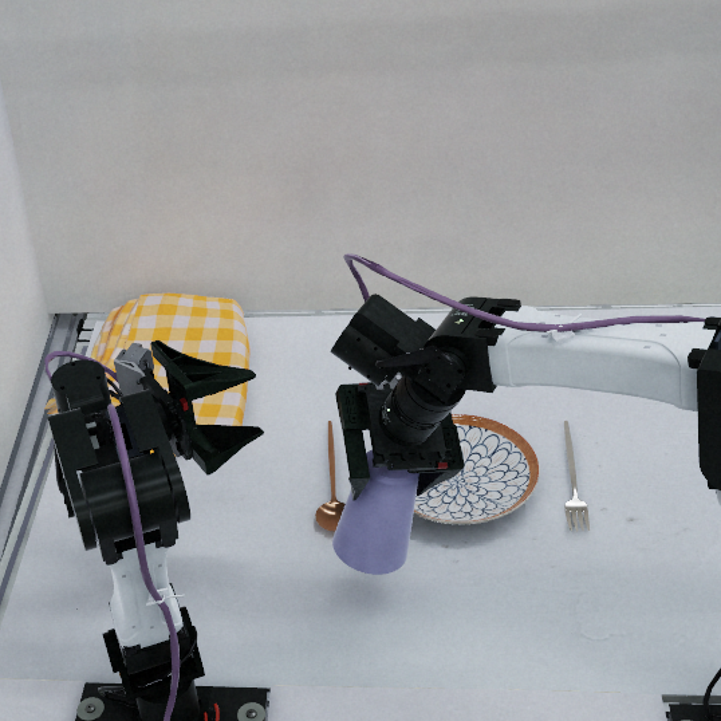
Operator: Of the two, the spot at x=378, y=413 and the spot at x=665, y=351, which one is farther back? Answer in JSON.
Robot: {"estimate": "spot at x=378, y=413"}
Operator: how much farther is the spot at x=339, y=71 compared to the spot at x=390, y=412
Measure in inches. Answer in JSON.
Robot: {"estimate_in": 17.5}
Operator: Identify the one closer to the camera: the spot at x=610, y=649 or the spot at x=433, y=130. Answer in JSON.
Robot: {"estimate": "spot at x=610, y=649"}
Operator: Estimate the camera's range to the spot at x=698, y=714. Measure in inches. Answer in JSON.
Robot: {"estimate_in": 46.8}
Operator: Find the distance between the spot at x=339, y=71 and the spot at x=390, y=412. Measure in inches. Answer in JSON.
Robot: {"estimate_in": 24.8}
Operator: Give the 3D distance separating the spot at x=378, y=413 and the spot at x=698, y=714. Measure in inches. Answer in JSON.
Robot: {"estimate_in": 17.3}
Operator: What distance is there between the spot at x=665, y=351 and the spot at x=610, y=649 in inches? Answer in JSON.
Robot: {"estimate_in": 17.9}
